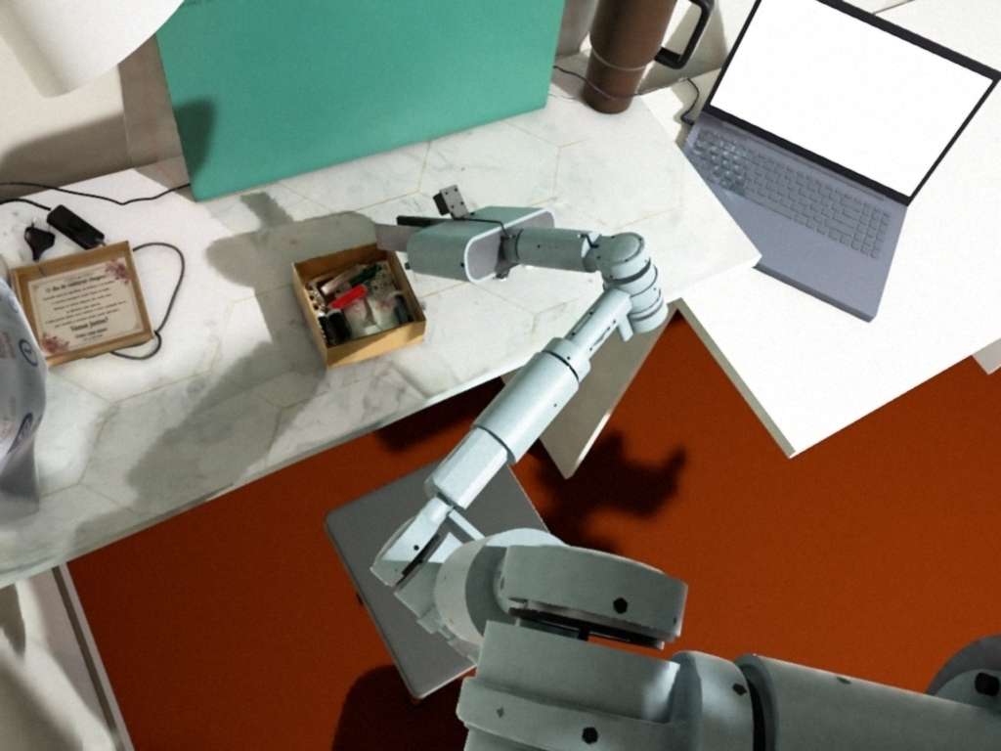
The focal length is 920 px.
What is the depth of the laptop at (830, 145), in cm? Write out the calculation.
Real span ≈ 36.1 cm
Edge pixels: (713, 84), (919, 192)
Apparent span = √((919 − 713)² + (192 − 84)²) = 233 px
Depth = focal length × real span ÷ apparent span = 920 × 36.1 ÷ 233 = 142.5 cm
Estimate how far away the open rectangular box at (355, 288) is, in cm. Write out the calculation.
Real span ≈ 13.4 cm
Edge pixels: (344, 249), (375, 355)
Apparent span = √((375 − 344)² + (355 − 249)²) = 110 px
Depth = focal length × real span ÷ apparent span = 920 × 13.4 ÷ 110 = 112.1 cm
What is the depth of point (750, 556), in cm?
197.0
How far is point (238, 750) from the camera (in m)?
1.633
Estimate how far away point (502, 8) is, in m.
1.162
